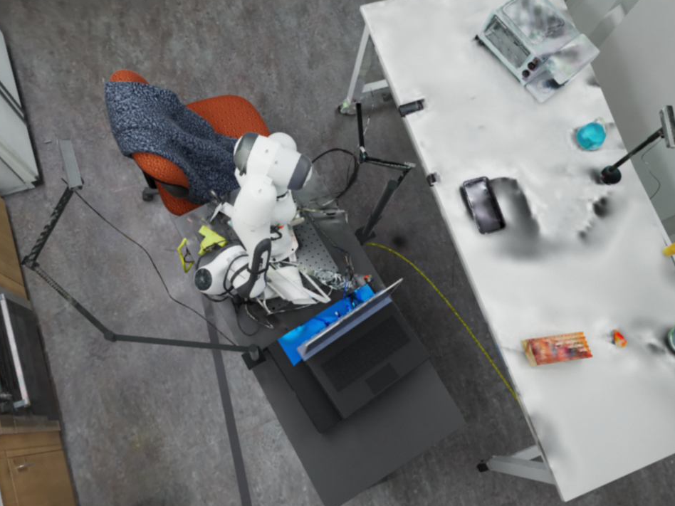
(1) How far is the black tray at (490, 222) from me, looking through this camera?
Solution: The camera is 2.34 meters from the black tray at (490, 222).
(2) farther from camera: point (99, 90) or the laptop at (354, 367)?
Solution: Point (99, 90) is the farther one.
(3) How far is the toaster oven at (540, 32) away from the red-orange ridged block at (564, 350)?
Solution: roughly 1.30 meters
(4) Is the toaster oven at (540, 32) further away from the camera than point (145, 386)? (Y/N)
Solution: N
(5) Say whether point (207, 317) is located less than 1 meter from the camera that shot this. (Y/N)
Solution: N
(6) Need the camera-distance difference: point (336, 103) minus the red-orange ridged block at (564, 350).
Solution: Point (336, 103) is 1.14 meters farther back.
